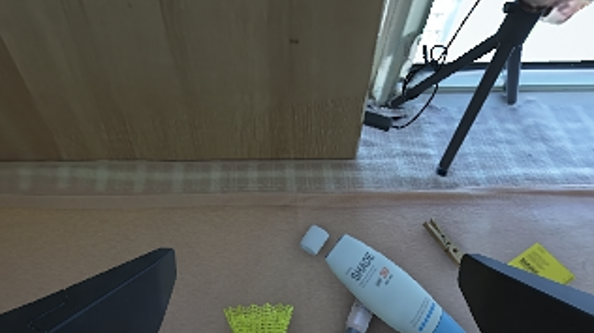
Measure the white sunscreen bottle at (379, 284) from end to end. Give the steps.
True span ≈ 12.0 cm
Edge pixels: (334, 246), (434, 329)
Span in the image = √((434 - 334)² + (329 - 246)²) = 130 px
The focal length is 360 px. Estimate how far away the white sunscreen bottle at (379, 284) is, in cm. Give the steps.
Distance = focal length · true span / span in the image = 360 · 12.0 / 130 = 33.2 cm
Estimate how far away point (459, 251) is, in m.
0.404
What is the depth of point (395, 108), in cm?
53.9
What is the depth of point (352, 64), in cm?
39.5
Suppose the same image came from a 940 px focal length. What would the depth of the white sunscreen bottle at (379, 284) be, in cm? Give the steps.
Distance = focal length · true span / span in the image = 940 · 12.0 / 130 = 86.8 cm
